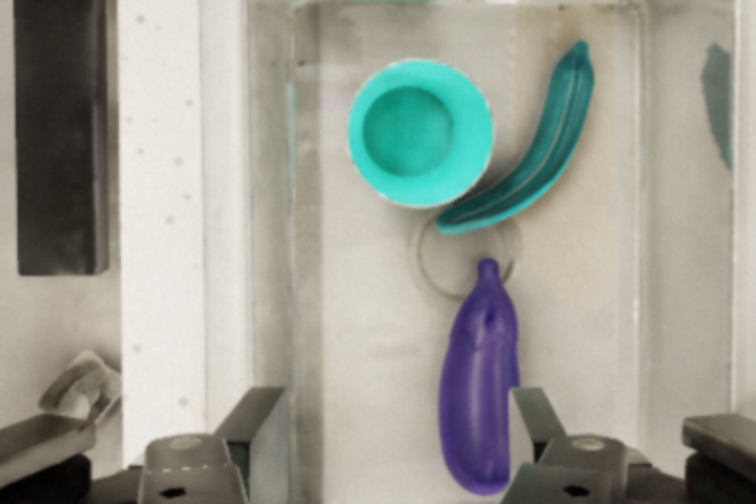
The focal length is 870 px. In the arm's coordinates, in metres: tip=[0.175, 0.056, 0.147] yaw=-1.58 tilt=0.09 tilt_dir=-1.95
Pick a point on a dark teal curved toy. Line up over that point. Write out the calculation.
Dark teal curved toy: at (580, 83)
Spot straight below the gripper: (377, 275)
Gap right in the image: about 0.077 m
Gap up in the image: about 0.077 m
Image right, in the arm's axes = (cos(yaw), sin(yaw)) = (cos(-1.58), sin(-1.58)) = (-0.009, -1.000)
Image up, in the arm's axes = (-sin(yaw), cos(yaw)) = (1.000, -0.009)
Move = gap right * image right + gap up * image up = 0.077 * (-0.009, -1.000) + 0.077 * (1.000, -0.009) = (0.076, -0.078) m
Goal = tip + move = (0.175, 0.056) + (0.076, -0.078) = (0.251, -0.022) m
Length of the move = sqrt(0.076^2 + (-0.078)^2) = 0.109 m
Already lined up (within 0.02 m)? 0.109 >= 0.02, so no
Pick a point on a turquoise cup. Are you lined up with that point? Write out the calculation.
Turquoise cup: at (419, 133)
Spot straight below the gripper: (377, 275)
Gap right in the image: about 0.016 m
Gap up in the image: about 0.057 m
Image right, in the arm's axes = (cos(yaw), sin(yaw)) = (cos(-1.58), sin(-1.58)) = (-0.009, -1.000)
Image up, in the arm's axes = (-sin(yaw), cos(yaw)) = (1.000, -0.009)
Move = gap right * image right + gap up * image up = 0.016 * (-0.009, -1.000) + 0.057 * (1.000, -0.009) = (0.057, -0.017) m
Goal = tip + move = (0.175, 0.056) + (0.057, -0.017) = (0.232, 0.039) m
Length of the move = sqrt(0.057^2 + (-0.017)^2) = 0.059 m
Lined up (within 0.02 m)? 0.059 >= 0.02, so no
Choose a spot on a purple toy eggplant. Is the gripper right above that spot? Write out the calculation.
Purple toy eggplant: at (478, 449)
Spot straight below the gripper: (377, 275)
Gap right in the image: about 0.037 m
Gap up in the image: about -0.060 m
Image right, in the arm's axes = (cos(yaw), sin(yaw)) = (cos(-1.58), sin(-1.58)) = (-0.009, -1.000)
Image up, in the arm's axes = (-sin(yaw), cos(yaw)) = (1.000, -0.009)
Move = gap right * image right + gap up * image up = 0.037 * (-0.009, -1.000) + (-0.060) * (1.000, -0.009) = (-0.060, -0.036) m
Goal = tip + move = (0.175, 0.056) + (-0.060, -0.036) = (0.115, 0.020) m
Length of the move = sqrt((-0.060)^2 + (-0.036)^2) = 0.070 m
Lined up (within 0.02 m)? 0.070 >= 0.02, so no
